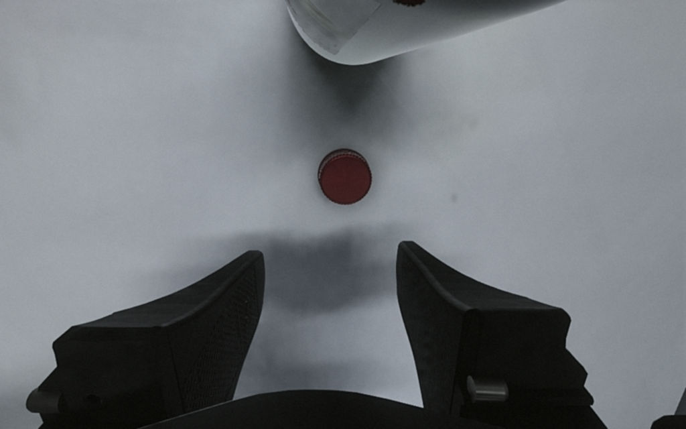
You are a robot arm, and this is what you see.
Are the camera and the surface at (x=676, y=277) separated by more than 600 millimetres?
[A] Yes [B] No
B
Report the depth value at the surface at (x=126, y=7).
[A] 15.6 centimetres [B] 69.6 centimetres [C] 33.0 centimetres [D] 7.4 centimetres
A
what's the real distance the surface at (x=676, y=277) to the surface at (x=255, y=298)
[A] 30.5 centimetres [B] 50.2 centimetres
A
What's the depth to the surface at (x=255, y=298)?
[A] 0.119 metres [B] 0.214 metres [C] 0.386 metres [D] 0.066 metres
A
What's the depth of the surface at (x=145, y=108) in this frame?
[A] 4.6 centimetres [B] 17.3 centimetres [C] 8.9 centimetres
B
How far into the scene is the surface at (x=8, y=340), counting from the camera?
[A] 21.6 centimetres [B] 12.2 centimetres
A
